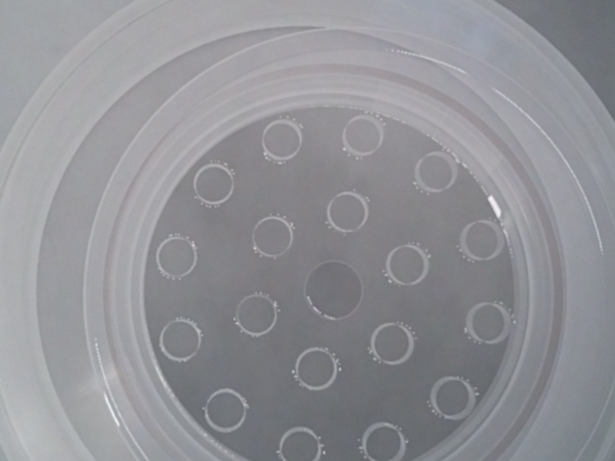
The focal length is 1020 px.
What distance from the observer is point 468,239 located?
0.499 ft

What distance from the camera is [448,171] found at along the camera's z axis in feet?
0.50

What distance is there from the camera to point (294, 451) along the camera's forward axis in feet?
0.49

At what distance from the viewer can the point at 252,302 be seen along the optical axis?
5.90 inches

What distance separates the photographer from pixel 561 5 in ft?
0.51

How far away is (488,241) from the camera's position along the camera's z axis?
0.15 meters

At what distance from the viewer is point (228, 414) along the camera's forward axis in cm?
14.9

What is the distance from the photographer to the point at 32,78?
0.15m
